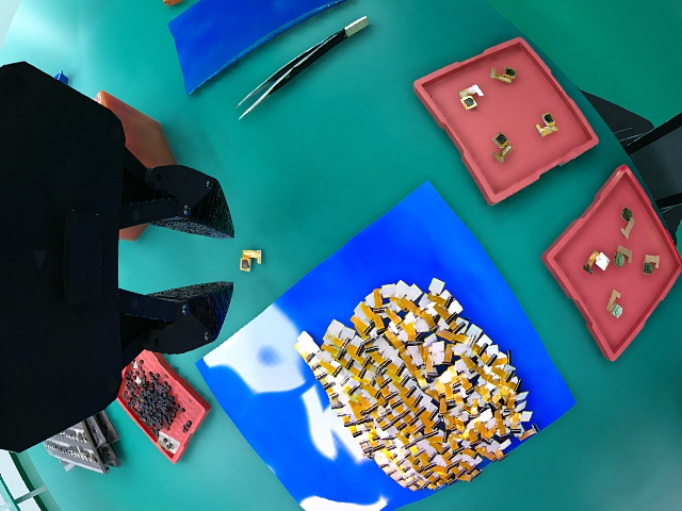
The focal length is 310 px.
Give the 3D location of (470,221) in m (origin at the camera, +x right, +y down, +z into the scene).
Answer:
(0.082, -0.021, 0.184)

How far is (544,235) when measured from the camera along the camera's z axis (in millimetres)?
172

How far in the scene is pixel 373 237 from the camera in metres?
0.20

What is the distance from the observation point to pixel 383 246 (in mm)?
194

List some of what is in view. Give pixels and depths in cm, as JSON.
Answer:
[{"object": "blue sheet", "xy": [415, 351], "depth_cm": 18.6}, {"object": "black tweezers", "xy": [329, 42], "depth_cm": 19.9}, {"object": "red tray", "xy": [155, 363], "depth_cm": 23.7}]

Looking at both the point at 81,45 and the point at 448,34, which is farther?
the point at 81,45

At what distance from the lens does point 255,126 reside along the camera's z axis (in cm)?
22.1

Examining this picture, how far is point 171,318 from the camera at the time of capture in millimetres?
112

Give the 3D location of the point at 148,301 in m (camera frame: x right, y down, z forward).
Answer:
(-0.071, 0.017, 0.098)

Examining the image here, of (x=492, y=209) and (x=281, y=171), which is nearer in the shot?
(x=492, y=209)

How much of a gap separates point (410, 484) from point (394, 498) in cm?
2.2

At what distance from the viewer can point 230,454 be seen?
8.75 inches

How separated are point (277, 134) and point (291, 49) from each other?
82mm

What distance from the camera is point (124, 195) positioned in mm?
93

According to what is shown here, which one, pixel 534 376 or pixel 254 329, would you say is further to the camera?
pixel 254 329

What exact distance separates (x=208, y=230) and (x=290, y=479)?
20.7 centimetres

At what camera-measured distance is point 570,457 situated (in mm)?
158

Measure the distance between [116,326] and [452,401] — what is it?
190mm
